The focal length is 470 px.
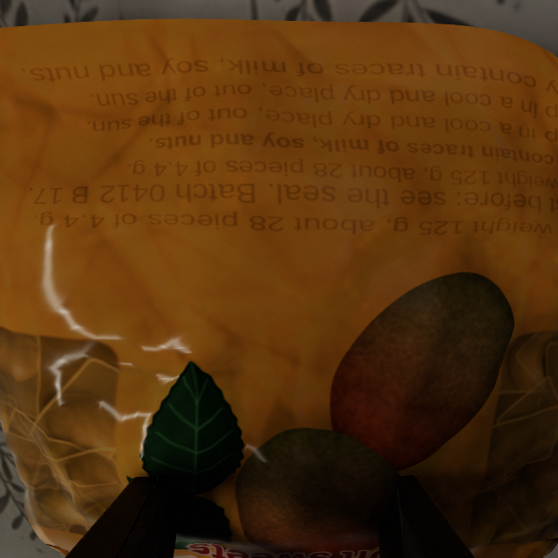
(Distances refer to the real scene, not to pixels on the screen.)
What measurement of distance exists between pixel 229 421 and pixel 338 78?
0.208ft

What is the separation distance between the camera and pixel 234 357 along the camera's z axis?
0.083 m

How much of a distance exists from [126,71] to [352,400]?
0.070m

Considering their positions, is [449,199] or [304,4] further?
[304,4]

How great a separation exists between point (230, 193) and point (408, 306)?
3.5cm

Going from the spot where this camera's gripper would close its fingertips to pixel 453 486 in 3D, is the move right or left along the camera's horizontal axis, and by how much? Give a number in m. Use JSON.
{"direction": "right", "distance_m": 0.035}

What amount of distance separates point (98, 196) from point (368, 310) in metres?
0.049

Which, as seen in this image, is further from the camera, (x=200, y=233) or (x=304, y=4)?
(x=304, y=4)

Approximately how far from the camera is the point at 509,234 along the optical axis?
0.269 feet

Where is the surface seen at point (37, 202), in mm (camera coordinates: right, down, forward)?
(-42, -13, 81)

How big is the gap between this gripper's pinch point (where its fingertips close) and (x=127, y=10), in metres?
0.127

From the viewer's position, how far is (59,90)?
8.2cm

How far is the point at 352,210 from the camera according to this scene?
0.251 feet

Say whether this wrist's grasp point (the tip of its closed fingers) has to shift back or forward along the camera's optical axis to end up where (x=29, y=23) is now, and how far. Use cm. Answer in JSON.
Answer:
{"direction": "forward", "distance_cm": 3.3}

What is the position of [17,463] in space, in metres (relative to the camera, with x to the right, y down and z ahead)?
(-0.055, 0.039, 0.099)

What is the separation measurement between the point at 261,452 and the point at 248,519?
0.065ft

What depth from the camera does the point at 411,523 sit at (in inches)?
2.95

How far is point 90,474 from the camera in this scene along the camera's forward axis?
0.092 m

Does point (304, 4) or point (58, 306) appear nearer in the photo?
point (58, 306)

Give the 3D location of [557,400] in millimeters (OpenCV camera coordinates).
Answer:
(58, 25, 98)

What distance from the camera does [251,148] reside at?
7.6 cm

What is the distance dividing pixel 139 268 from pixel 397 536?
6.7 centimetres

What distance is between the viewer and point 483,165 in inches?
3.14

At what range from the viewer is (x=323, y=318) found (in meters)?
0.080

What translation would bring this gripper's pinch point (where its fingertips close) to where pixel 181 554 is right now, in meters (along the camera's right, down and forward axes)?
(-0.023, 0.020, 0.014)
